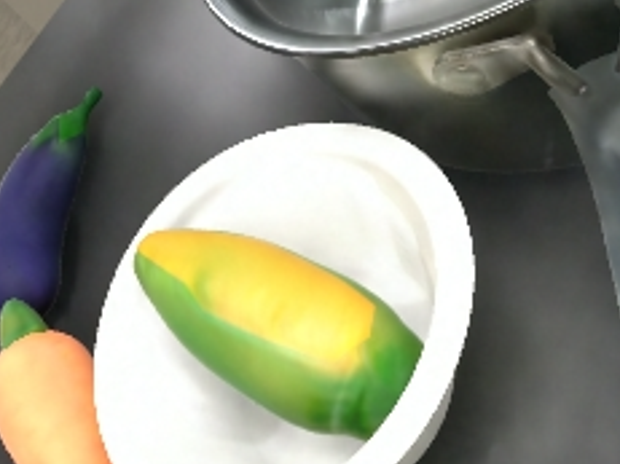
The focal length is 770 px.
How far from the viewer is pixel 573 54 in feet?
0.562

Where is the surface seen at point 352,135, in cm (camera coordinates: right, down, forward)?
(1.1, -2.6, 21.0)

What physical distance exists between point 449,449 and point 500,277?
49 mm

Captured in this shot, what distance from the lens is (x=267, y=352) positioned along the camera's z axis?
19.7 centimetres

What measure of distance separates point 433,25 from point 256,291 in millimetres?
83

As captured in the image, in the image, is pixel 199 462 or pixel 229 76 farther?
pixel 229 76

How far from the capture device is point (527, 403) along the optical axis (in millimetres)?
201

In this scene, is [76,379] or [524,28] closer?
[524,28]

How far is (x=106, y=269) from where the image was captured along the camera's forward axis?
12.95 inches

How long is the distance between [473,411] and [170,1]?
27.5 centimetres

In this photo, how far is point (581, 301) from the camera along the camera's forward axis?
8.05 inches

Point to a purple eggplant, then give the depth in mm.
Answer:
(60, 156), 353 mm

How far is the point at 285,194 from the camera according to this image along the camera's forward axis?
0.771 feet

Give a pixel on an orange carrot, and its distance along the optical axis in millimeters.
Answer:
[36,358], 268 millimeters

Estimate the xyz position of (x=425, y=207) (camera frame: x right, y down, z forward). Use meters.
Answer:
(0.027, -0.006, 0.187)

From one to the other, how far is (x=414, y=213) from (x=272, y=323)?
46mm

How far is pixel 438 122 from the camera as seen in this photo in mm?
204

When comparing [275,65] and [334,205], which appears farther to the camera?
[275,65]

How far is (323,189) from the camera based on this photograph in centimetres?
22.7
